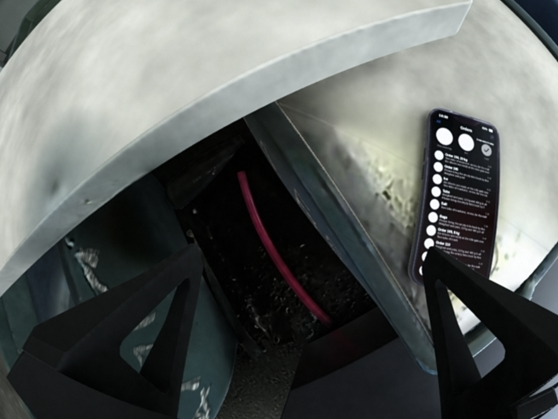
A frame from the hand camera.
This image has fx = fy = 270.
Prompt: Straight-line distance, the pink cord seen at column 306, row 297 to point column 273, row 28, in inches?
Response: That's roughly 22.2 inches.

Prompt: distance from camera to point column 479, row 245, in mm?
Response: That's 170 millimetres.

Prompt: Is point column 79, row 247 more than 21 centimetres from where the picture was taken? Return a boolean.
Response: true

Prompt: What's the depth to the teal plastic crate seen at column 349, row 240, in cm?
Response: Maybe 19.2 centimetres.

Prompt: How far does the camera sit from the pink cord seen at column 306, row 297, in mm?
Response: 595 millimetres, roughly.

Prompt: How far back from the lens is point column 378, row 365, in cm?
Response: I'd estimate 34.7 centimetres.

